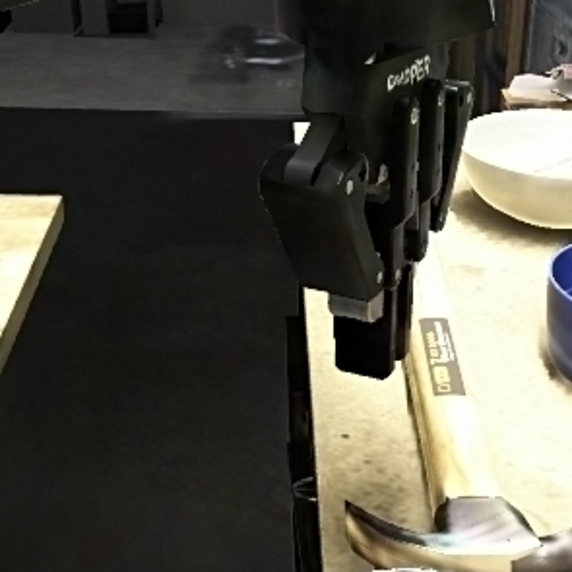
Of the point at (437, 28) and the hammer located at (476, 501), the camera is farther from the hammer located at (476, 501).
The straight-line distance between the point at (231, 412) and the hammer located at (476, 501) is 1.86 metres.
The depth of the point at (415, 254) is 0.39 metres.
